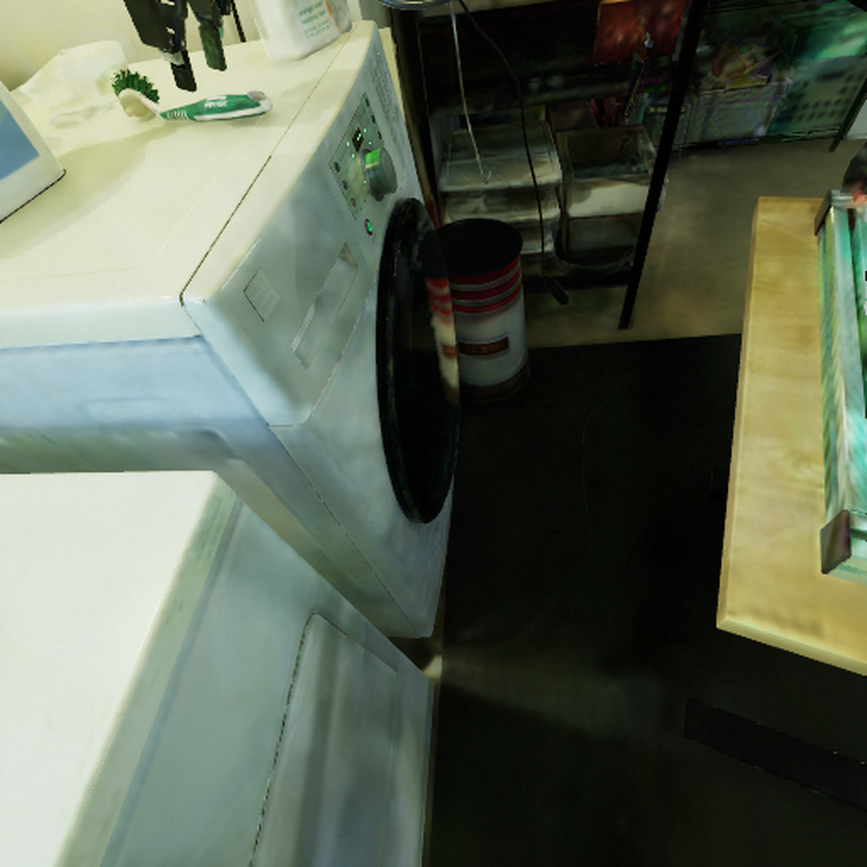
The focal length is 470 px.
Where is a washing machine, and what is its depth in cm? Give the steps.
Position in the image: (420, 293)
Endpoints: (408, 198), (425, 522)
Span in the image = sqrt((425 - 408)**2 + (522 - 198)**2) = 324 px
Real span ~ 49.1 cm
Depth = focal length * real span / span in the image = 470 * 49.1 / 324 = 71.2 cm
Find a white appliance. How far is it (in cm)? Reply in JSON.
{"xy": [346, 723], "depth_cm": 54.7}
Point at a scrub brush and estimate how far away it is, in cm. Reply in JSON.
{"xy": [146, 97], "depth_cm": 59.5}
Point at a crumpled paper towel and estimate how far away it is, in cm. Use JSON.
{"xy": [60, 88], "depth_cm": 68.5}
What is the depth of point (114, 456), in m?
0.531
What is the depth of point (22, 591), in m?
0.312
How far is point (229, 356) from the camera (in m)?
0.376
